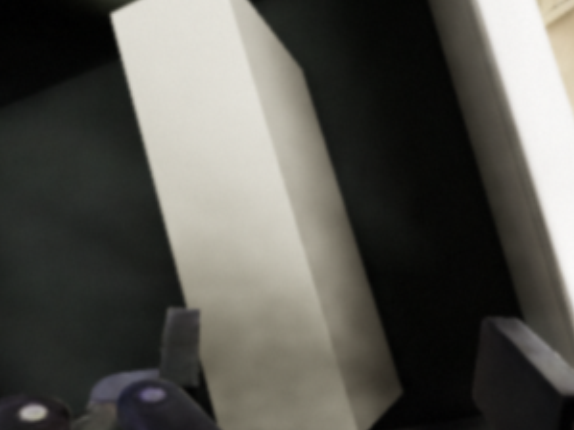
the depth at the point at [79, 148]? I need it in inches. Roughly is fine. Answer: 22 inches
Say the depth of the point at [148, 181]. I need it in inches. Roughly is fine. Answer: 21 inches
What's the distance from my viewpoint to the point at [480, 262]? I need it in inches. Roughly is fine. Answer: 18 inches
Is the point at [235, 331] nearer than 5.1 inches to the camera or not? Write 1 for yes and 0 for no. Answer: 0
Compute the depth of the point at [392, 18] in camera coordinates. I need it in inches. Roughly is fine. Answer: 19 inches
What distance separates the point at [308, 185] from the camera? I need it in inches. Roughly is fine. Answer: 15 inches
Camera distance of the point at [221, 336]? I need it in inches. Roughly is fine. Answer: 13 inches
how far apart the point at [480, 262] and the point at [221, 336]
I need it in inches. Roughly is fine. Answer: 8 inches
